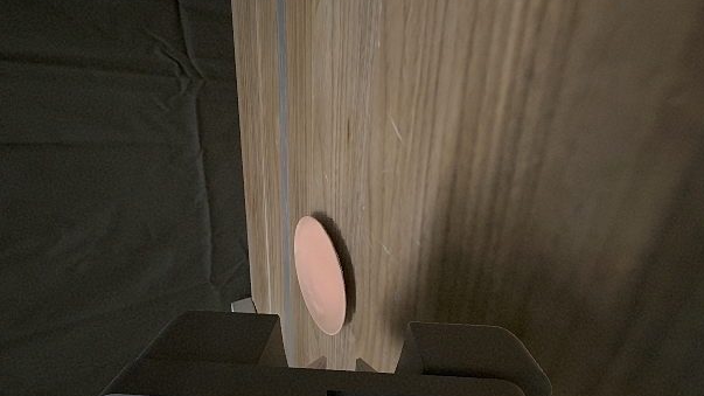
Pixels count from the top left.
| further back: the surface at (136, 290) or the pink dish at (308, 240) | the surface at (136, 290) |
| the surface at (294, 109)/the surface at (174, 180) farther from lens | the surface at (174, 180) |
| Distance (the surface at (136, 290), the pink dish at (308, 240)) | 0.44 metres |
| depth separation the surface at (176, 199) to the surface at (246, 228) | 0.10 metres |
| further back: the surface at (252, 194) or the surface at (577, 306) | the surface at (252, 194) |
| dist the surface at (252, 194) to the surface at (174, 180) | 0.14 metres |
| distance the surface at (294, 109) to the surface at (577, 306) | 0.24 metres |
